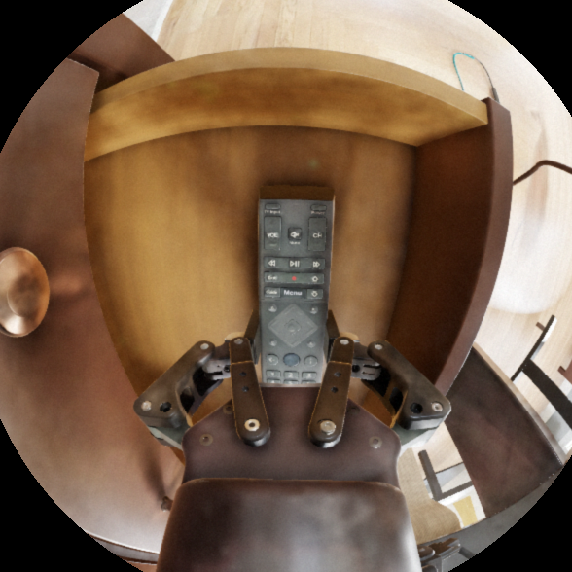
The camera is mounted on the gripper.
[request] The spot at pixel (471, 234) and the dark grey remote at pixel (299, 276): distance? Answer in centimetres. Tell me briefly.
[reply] About 9.9 centimetres apart.
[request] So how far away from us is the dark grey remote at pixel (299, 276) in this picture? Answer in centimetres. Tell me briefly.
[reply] 13.1 centimetres.
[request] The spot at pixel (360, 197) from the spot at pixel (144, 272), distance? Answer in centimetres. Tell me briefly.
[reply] 18.3 centimetres or so.
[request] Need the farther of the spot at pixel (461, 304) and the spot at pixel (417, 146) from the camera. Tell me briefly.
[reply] The spot at pixel (417, 146).
